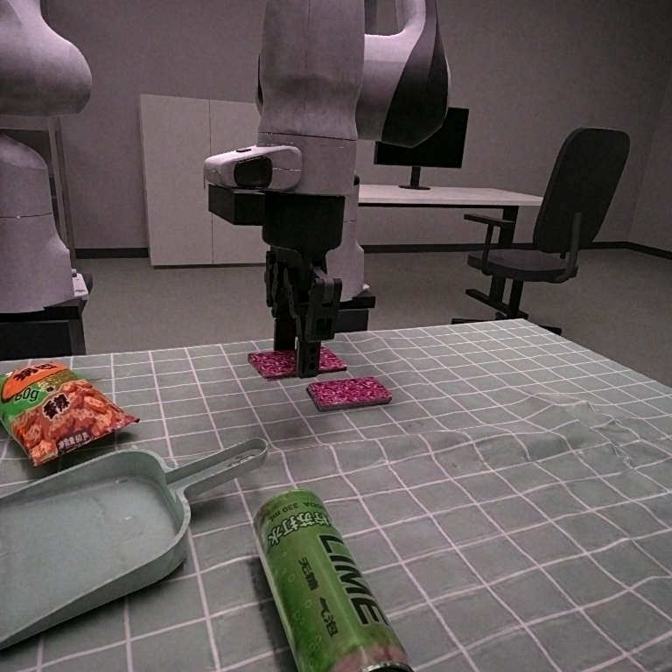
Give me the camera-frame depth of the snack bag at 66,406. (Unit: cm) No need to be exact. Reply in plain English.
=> About 50 cm from the camera.
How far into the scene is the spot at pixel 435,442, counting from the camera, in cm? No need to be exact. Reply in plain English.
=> 53 cm.
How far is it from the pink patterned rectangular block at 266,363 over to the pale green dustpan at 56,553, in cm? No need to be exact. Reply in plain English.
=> They're about 23 cm apart.
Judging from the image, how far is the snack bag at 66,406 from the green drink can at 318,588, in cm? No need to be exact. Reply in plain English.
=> About 33 cm, straight-line.
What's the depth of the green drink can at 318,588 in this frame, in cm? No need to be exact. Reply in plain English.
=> I'd estimate 30 cm.
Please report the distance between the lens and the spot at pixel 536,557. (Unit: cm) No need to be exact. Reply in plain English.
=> The camera is 40 cm from the spot at pixel 536,557.
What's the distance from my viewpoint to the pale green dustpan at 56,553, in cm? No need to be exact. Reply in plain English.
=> 38 cm, roughly.
